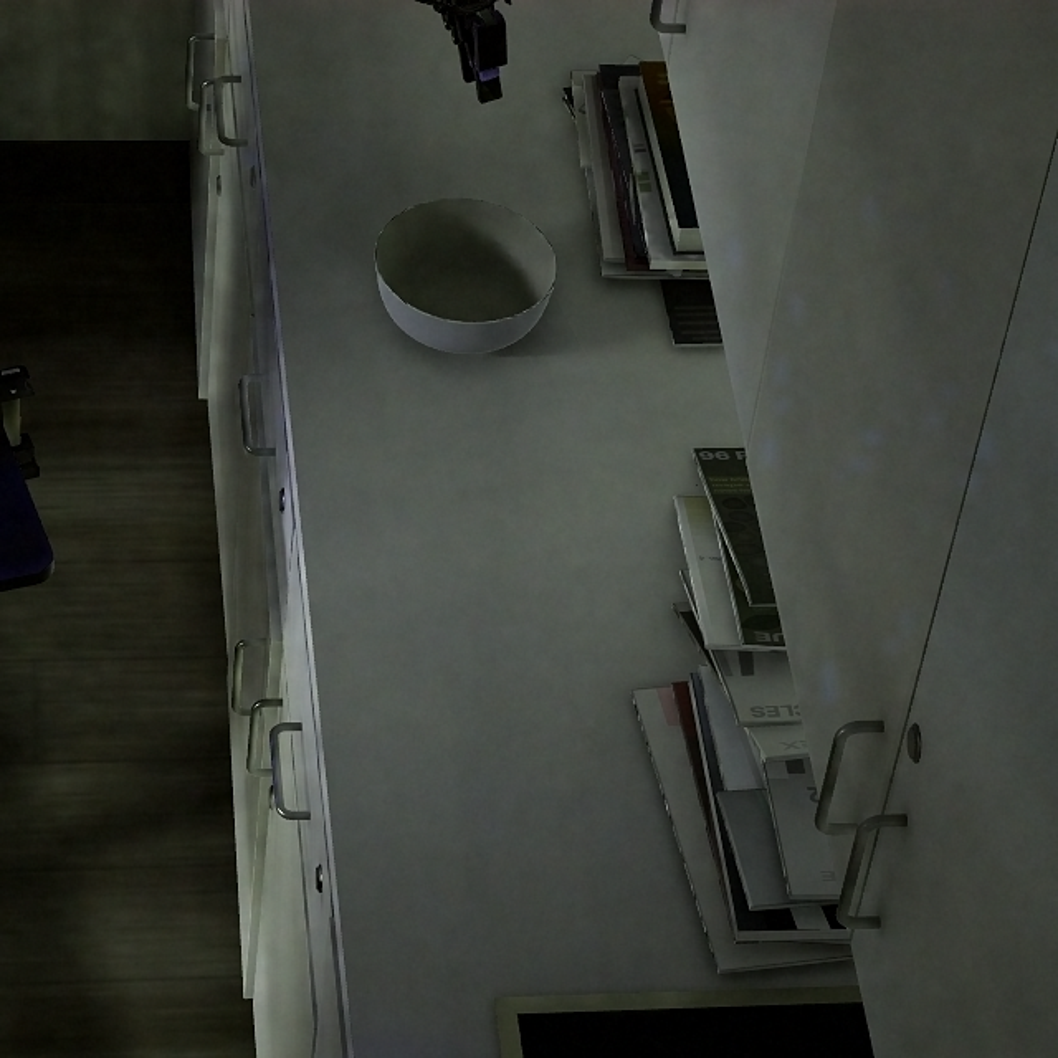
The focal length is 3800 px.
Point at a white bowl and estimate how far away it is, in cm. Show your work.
Location: (440, 260)
Edge pixels: (376, 276), (557, 276)
Size in pixels = 557 - 376 = 181 px
Real size ≈ 16.8 cm
Depth = focal length × real size / size in pixels = 3800 × 16.8 / 181 = 352.7 cm
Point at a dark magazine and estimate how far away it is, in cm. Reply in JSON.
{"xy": [767, 630], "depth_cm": 320.5}
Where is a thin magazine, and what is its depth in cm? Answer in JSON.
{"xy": [615, 124], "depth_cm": 373.6}
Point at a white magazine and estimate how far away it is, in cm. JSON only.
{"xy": [584, 152], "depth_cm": 373.0}
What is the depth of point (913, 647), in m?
2.312
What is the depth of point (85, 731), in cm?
430.0
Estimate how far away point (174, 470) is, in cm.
460.0
